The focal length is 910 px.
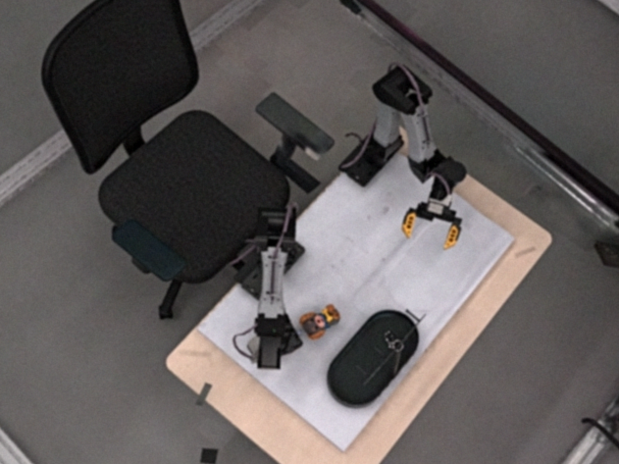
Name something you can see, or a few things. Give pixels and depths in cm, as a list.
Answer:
- office chair (183, 177): 281.7 cm
- black oval tray (354, 362): 238.5 cm
- plush dog toy (324, 319): 238.6 cm

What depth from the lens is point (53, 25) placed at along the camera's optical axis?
3.569 meters

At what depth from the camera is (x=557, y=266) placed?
10.660 ft

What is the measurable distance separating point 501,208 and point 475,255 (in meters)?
0.189

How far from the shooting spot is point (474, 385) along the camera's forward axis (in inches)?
119.73

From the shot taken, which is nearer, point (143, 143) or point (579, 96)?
point (143, 143)

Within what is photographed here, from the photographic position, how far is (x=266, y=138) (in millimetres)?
3405

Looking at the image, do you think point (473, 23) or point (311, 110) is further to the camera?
point (473, 23)

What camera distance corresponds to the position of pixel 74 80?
8.009 ft

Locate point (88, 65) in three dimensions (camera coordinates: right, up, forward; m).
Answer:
(-0.600, 0.453, 2.468)

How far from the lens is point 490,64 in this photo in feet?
11.858

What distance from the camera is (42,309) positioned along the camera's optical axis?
306.6 centimetres

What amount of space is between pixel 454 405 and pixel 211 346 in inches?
39.13

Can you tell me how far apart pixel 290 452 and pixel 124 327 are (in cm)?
98.2

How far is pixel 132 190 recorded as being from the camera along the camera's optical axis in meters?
2.786

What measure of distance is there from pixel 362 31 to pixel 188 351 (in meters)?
1.760

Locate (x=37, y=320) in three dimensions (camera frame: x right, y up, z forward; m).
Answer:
(-0.913, -0.297, 3.049)

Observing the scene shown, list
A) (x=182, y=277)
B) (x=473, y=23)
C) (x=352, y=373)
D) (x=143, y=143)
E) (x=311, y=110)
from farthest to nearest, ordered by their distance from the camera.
1. (x=473, y=23)
2. (x=311, y=110)
3. (x=143, y=143)
4. (x=182, y=277)
5. (x=352, y=373)
